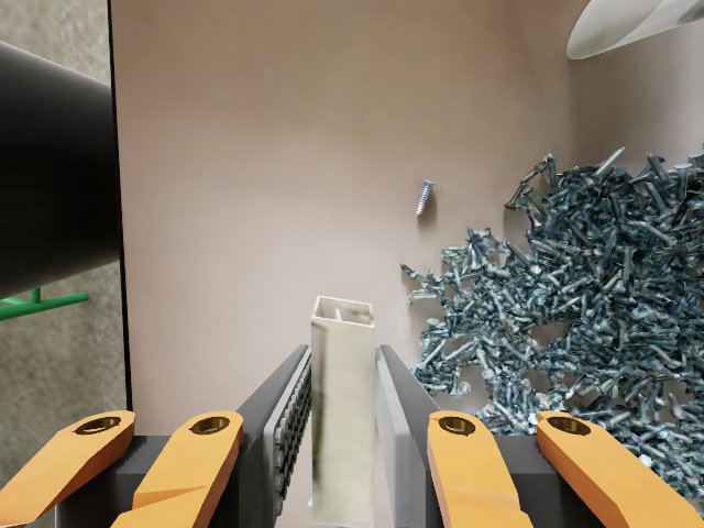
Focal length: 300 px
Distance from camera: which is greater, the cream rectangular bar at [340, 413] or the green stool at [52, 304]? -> green stool
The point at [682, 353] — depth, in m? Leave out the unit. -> 0.182
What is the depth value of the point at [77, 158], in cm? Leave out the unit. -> 16.9
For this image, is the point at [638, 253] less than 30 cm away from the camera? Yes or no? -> yes
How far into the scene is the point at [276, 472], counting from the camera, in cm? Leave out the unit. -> 6.2
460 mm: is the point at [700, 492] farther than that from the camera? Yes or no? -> no
